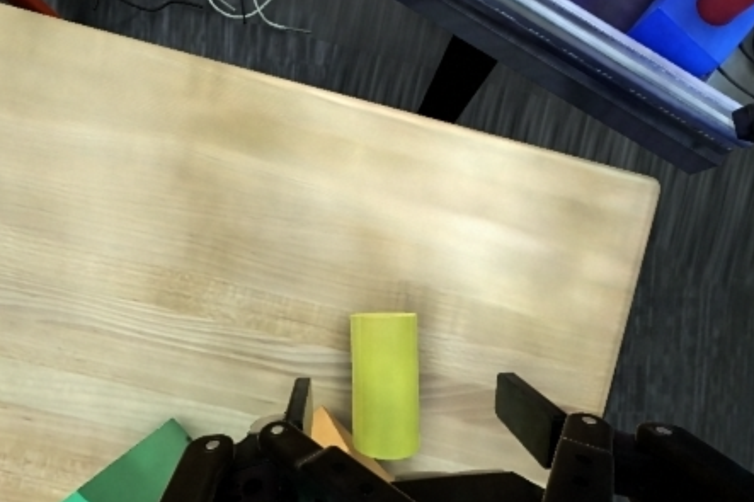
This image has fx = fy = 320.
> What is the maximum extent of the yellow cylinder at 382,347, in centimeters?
7.6
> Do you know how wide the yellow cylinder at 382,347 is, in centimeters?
3.6
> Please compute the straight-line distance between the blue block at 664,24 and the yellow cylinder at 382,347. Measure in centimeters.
39.3
